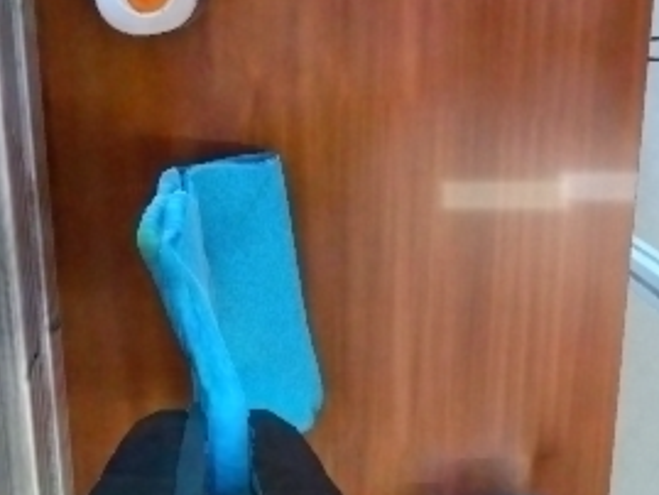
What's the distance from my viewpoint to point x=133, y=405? About 0.281 metres.
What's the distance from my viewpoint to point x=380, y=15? About 0.243 metres.
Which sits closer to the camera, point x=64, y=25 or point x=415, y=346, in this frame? Point x=64, y=25.
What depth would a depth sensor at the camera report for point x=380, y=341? About 0.278 metres.
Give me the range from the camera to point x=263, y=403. About 0.261 metres.
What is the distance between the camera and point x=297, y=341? About 0.266 metres.
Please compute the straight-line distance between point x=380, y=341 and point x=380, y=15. About 0.115 metres.
